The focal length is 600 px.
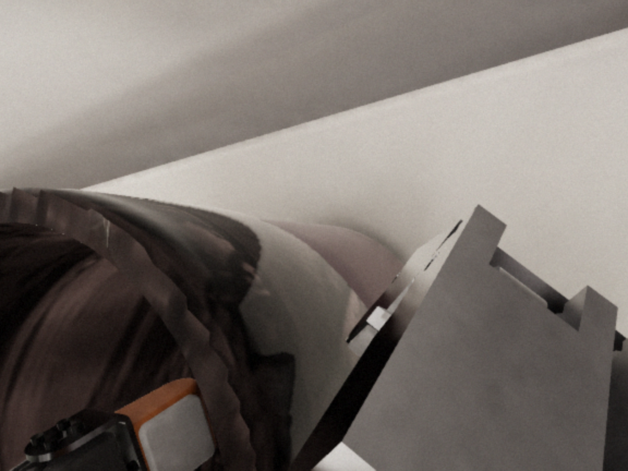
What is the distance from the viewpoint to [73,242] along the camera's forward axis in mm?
262

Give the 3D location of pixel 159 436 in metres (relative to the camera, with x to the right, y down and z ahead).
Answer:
(-0.048, 0.063, 0.185)

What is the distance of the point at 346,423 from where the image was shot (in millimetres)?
70

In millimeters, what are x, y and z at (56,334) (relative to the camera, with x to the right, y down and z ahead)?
(-135, 52, 310)

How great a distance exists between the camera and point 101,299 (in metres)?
0.326

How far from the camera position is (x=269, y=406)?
172 millimetres

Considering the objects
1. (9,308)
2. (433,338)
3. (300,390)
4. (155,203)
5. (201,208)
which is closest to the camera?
(433,338)

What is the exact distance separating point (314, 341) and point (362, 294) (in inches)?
3.33

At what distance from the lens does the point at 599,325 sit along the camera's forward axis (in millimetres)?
105

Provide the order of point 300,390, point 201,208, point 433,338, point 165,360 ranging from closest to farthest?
point 433,338 < point 300,390 < point 201,208 < point 165,360

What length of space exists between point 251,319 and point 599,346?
0.353ft

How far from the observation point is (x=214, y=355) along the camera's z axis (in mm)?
165

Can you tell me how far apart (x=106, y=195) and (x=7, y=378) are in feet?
0.469

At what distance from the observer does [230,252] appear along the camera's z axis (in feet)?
0.688

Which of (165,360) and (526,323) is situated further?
(165,360)

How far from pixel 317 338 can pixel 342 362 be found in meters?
0.019

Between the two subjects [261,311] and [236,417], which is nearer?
[236,417]

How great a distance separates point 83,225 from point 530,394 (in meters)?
0.145

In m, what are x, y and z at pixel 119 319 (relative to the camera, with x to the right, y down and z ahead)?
(-0.114, 0.050, 0.347)

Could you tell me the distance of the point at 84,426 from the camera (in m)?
0.174

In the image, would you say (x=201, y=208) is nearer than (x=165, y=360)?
Yes

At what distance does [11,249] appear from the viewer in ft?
0.794
